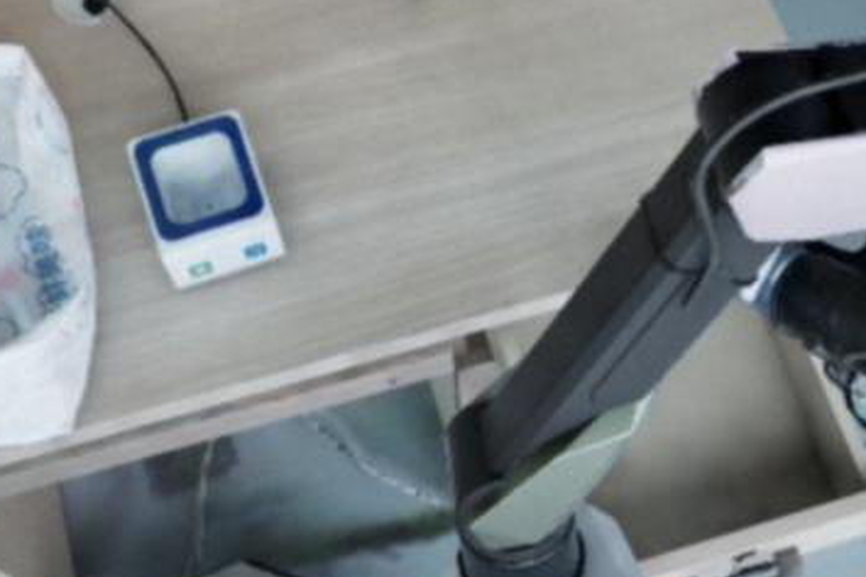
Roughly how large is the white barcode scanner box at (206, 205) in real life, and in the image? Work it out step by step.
Physical span ≈ 12.7 cm
Endpoints: (179, 124), (229, 273)
Apparent span = √((229 - 179)² + (273 - 124)²) = 157 px
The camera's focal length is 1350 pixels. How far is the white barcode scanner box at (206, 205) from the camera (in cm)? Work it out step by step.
Distance = focal length · physical span / apparent span = 1350 · 12.7 / 157 = 109.2 cm
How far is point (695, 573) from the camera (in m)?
1.09
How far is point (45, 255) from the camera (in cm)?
111.6
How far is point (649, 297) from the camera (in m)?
0.69
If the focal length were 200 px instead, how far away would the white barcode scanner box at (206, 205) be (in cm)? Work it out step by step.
Distance = focal length · physical span / apparent span = 200 · 12.7 / 157 = 16.2 cm
